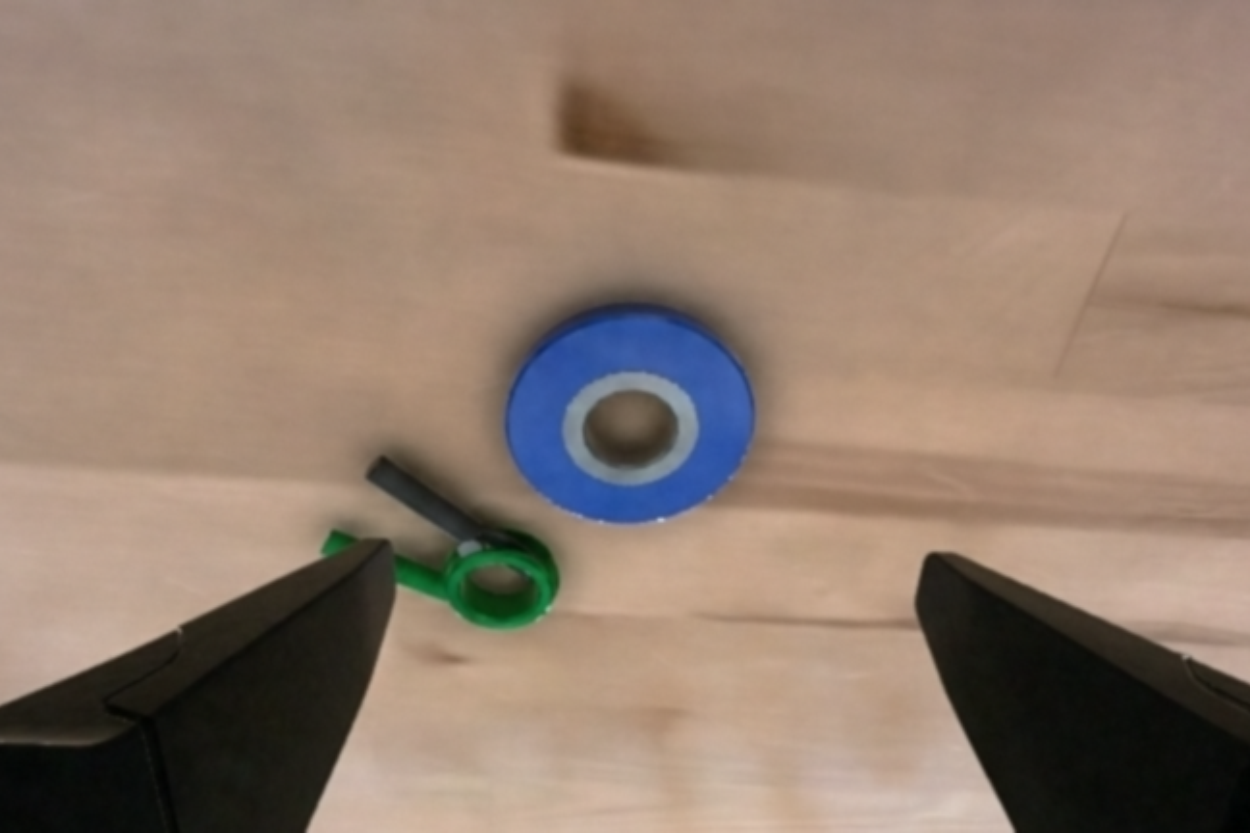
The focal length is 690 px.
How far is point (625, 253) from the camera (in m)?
0.16
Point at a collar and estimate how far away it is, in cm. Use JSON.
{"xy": [516, 558], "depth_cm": 19.6}
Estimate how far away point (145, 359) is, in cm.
17.4
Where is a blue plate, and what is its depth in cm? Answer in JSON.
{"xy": [687, 351], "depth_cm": 16.6}
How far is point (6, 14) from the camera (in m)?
0.13
